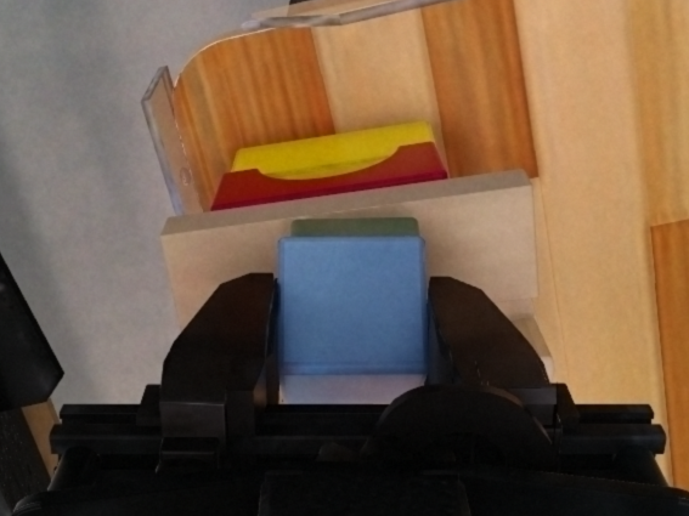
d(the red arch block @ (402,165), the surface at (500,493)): 12.3 centimeters.
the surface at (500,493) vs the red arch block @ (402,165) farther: The red arch block @ (402,165).
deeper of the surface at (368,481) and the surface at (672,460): The surface at (672,460).
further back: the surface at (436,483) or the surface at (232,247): The surface at (232,247).
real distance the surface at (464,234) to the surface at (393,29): 8.4 centimeters.
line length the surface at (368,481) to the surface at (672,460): 24.6 centimeters.
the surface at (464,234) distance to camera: 22.4 centimeters.
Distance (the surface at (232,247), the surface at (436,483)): 10.6 centimeters.
